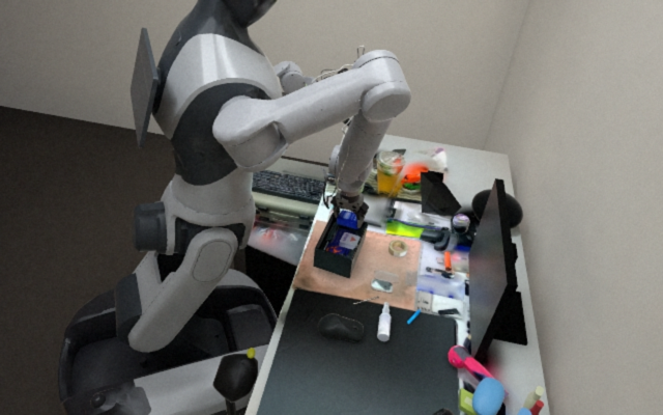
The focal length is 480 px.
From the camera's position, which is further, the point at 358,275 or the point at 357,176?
the point at 358,275

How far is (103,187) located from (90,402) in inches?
65.67

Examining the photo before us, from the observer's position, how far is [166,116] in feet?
3.540

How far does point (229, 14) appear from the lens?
1.021 metres

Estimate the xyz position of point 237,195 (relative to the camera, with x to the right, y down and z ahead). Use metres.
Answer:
(-0.249, -0.032, 1.283)

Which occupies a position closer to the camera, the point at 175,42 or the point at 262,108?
the point at 262,108

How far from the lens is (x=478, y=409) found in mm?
1057

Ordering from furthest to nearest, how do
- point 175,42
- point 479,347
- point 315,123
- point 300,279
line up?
point 300,279
point 479,347
point 175,42
point 315,123

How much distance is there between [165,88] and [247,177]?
1.030 feet

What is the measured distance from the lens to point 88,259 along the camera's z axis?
2369 mm

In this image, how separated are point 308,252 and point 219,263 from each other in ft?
0.869

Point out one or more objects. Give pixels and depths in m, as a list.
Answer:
- tan-pink mat [329, 282]: 1.378 m
- pink rounded gadget [459, 353]: 1.176 m
- black monitor [485, 288]: 1.184 m

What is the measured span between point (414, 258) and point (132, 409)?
963mm

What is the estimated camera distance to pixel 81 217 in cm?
260.0

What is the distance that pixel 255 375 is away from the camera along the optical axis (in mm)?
1314

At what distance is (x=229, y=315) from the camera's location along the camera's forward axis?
1.887 m

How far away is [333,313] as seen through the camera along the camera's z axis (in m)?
1.258

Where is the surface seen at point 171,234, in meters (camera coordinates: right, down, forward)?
(-0.437, 0.075, 1.317)
